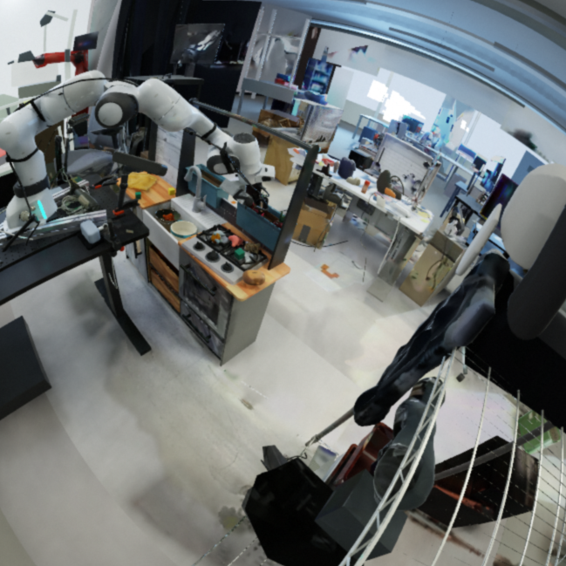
(1) distance from camera to the point at (474, 430)?
Solution: Approx. 1.43 metres.
(2) Which of the point at (400, 308) and the point at (164, 328) is at the front, depth-wise?
Solution: The point at (164, 328).
(3) Please tell me the depth of the point at (303, 330) as seen from the camera.
Solution: Approx. 1.71 metres.
(4) Estimate the distance between the camera and the oven located at (210, 310).
Solution: Approx. 1.20 metres.
(5) Relative to the point at (45, 410), how far back does the point at (137, 327) sit?
Solution: Approx. 0.49 metres.
(6) How far back from the lens is the point at (119, 550)?
Solution: Approx. 0.61 metres.
(7) Estimate how far the point at (400, 308) lies from the oven located at (210, 310) in the physical scene.
Solution: Approx. 1.55 metres.
(8) If you stretched a string from the point at (164, 328) straight to the point at (303, 330), how long would it be?
Solution: Approx. 0.82 metres.
